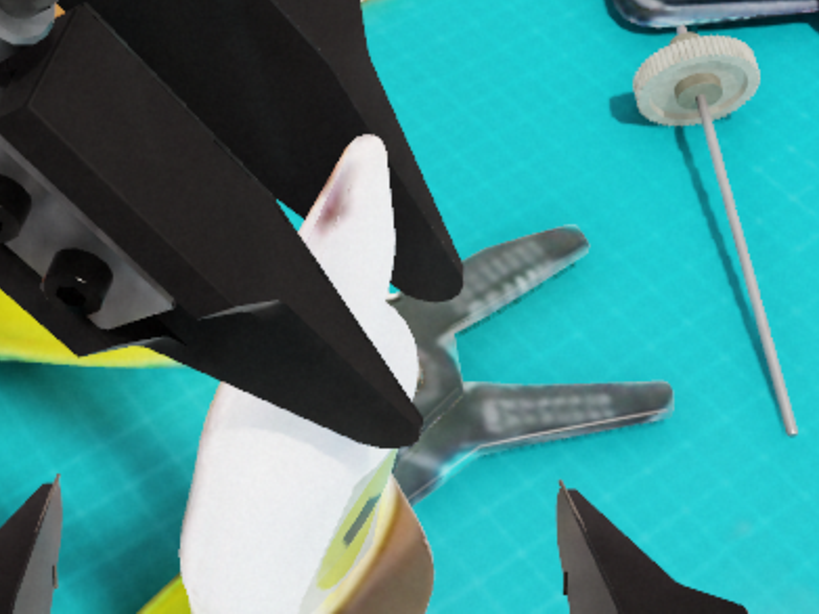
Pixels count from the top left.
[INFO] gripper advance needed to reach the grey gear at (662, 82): 6.3 inches
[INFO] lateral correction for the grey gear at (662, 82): 3.2 inches right
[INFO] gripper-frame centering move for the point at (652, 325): 2.9 inches right, 1.4 inches down
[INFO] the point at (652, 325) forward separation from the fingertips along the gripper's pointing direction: 4.8 inches
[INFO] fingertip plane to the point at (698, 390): 4.2 inches
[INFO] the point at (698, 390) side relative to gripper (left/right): right
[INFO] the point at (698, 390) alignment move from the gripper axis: 3.1 inches right, 1.7 inches down
